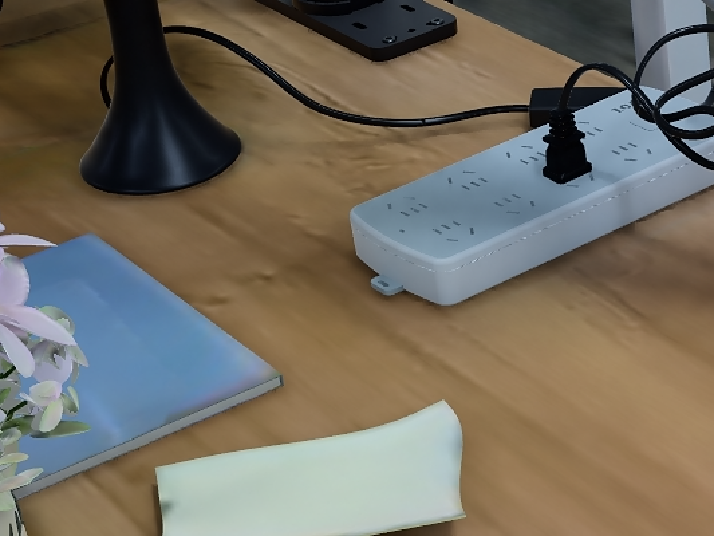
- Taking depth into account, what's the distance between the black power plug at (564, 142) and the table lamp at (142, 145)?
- 0.9 ft or so.
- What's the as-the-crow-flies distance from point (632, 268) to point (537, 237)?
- Best guess: 0.2 ft.
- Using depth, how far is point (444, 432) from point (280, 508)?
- Close to 0.3 ft.
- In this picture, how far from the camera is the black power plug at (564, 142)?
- Estimated at 4.3 ft.
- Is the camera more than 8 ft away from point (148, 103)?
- no
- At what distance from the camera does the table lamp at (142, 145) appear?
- It's about 4.7 ft away.
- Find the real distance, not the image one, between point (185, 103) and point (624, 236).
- Roughly 1.0 ft in a straight line.
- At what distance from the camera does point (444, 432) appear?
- Close to 3.7 ft.
